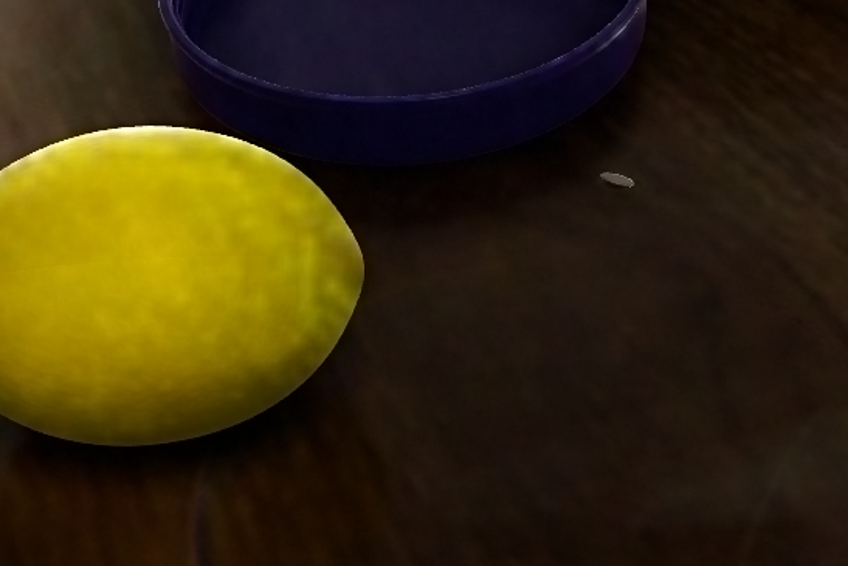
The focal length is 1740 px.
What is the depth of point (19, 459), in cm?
25.6
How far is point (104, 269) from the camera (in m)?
0.229
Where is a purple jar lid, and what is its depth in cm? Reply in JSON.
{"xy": [476, 10], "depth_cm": 34.5}
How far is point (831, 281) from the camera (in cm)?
27.8
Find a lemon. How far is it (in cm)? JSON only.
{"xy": [168, 279], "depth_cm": 22.9}
